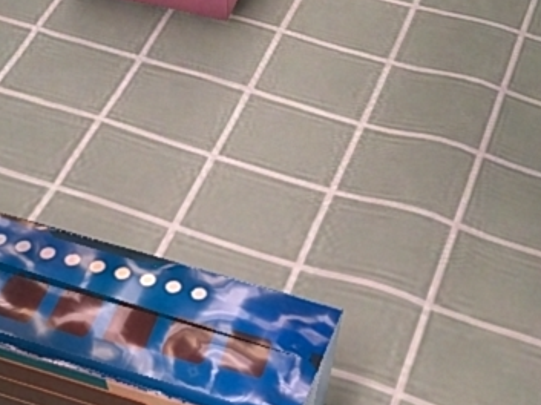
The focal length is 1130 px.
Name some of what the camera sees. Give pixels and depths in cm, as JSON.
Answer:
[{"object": "long blue box", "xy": [42, 306], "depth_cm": 31.9}]

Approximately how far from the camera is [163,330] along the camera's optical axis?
12.43 inches

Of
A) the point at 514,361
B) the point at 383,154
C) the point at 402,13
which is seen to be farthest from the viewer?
the point at 402,13

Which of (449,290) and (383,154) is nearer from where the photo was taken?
(449,290)

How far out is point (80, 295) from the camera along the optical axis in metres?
0.322

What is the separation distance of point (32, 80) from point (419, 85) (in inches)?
6.19

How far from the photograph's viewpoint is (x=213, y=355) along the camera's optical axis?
0.311m

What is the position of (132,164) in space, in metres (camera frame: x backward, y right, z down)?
(-0.431, -0.052, -0.014)

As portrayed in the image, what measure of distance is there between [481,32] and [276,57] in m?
0.089

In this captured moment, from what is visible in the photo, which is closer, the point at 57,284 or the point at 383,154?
the point at 57,284

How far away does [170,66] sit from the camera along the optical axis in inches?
18.45

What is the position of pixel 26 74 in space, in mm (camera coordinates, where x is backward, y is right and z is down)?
(-461, -99, -52)

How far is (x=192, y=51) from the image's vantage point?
1.558 ft

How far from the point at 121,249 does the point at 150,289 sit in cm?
1.7

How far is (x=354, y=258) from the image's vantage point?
0.405 m

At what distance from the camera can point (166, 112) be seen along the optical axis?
0.451 m

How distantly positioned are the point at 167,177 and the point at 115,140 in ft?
0.090

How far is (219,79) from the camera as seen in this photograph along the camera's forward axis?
0.465 m
